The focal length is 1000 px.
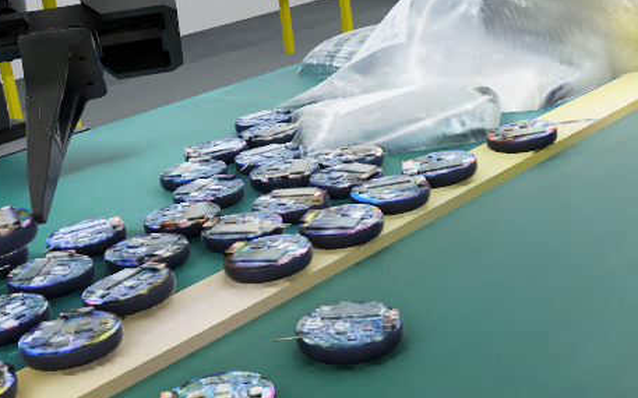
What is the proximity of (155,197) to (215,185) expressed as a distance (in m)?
0.05

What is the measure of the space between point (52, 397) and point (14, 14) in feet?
0.53

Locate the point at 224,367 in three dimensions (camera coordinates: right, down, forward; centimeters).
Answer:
(-4.0, 7.1, 41.7)

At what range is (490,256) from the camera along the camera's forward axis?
1.642ft

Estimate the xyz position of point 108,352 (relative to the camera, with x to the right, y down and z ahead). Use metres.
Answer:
(-0.090, 0.065, 0.418)

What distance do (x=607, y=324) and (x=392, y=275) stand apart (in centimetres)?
11.3

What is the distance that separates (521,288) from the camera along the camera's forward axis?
0.46 m

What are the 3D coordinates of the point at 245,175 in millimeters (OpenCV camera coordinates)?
(-50, -16, 668)

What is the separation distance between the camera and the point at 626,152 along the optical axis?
0.64m

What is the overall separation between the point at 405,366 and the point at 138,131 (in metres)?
0.49

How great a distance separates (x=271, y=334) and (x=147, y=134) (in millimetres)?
415

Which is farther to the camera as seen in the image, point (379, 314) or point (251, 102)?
point (251, 102)

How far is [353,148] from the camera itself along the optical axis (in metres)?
0.66

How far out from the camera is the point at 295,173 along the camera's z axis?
62.3 cm

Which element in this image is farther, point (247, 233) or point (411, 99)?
point (411, 99)

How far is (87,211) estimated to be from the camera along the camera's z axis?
2.086 feet

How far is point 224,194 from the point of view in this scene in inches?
23.66

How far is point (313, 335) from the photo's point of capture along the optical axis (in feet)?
1.36

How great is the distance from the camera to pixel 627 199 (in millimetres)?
556

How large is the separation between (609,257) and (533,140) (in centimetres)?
16.7

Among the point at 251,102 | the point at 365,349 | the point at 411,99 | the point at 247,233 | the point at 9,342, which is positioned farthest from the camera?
the point at 251,102

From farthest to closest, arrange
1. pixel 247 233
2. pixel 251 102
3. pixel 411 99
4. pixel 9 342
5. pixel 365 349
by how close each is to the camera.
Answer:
pixel 251 102 > pixel 411 99 > pixel 247 233 > pixel 9 342 > pixel 365 349
